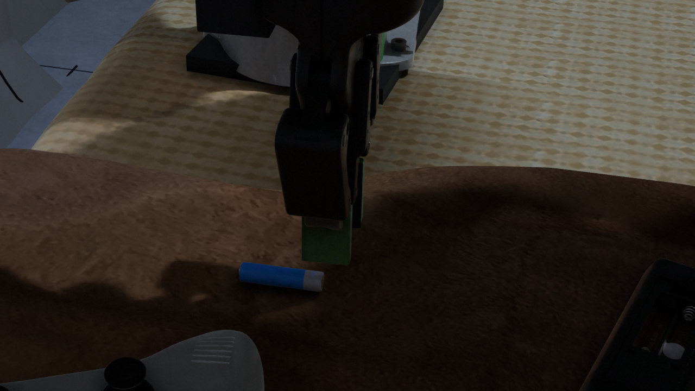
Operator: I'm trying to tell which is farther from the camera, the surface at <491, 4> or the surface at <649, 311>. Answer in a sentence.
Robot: Comparing how far the surface at <491, 4> and the surface at <649, 311> are from the camera, the farther is the surface at <491, 4>.
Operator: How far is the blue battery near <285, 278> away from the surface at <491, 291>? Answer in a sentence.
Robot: The blue battery near <285, 278> and the surface at <491, 291> sit about 4.2 inches from each other.
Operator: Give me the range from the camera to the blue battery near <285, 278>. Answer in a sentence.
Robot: The blue battery near <285, 278> sits 22.7 inches from the camera.
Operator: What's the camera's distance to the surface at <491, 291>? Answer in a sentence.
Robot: The camera depth at the surface at <491, 291> is 22.9 inches.
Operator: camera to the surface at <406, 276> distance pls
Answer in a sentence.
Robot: The camera is separated from the surface at <406, 276> by 23.4 inches.
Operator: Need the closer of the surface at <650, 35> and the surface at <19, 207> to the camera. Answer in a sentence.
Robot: In the depth comparison of the surface at <650, 35> and the surface at <19, 207>, the closer one is the surface at <19, 207>.
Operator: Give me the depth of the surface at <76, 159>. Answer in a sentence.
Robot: Seen from the camera, the surface at <76, 159> lies at a depth of 27.1 inches.
